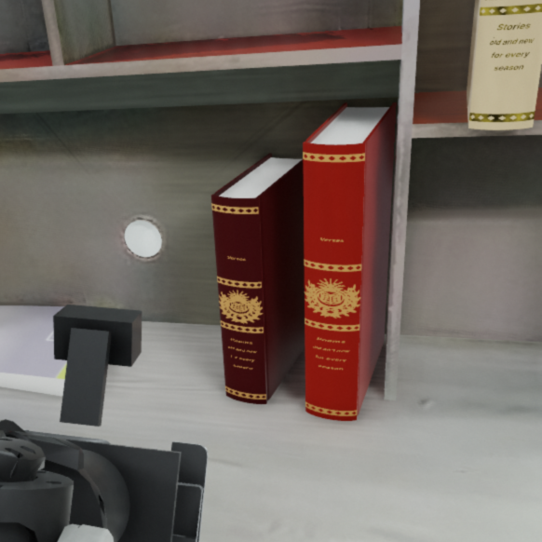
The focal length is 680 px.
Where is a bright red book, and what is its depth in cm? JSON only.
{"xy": [341, 243], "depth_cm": 59.5}
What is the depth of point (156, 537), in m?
0.344
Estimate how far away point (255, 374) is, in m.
0.702
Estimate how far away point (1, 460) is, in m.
0.223
